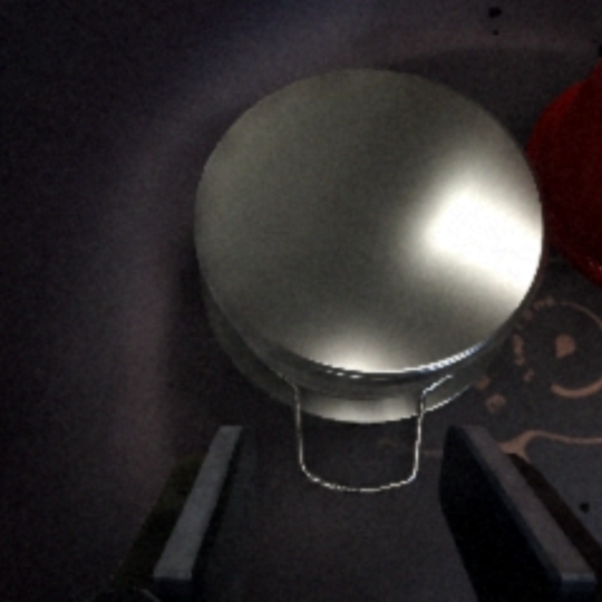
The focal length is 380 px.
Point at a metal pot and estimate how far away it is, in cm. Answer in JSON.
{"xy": [321, 230], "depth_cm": 8.7}
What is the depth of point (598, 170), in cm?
10.0
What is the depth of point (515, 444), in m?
0.104
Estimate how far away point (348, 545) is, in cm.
9.8
